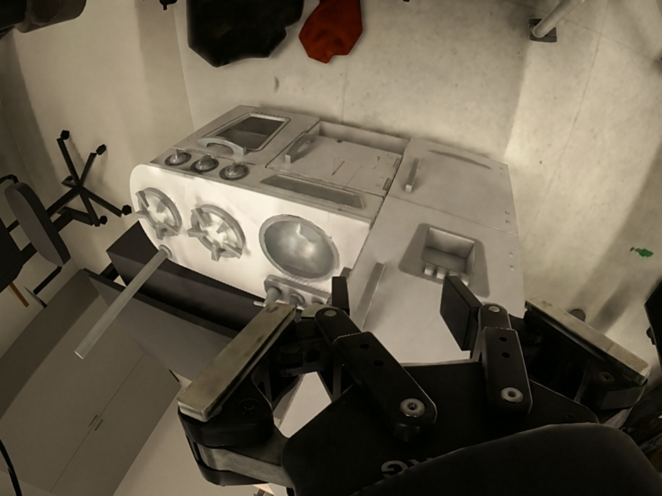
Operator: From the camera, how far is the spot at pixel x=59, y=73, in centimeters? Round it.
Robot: 117
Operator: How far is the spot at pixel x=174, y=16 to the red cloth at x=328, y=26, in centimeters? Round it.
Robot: 56
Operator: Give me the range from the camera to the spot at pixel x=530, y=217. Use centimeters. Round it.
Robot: 89
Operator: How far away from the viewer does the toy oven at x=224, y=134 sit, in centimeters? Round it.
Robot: 78
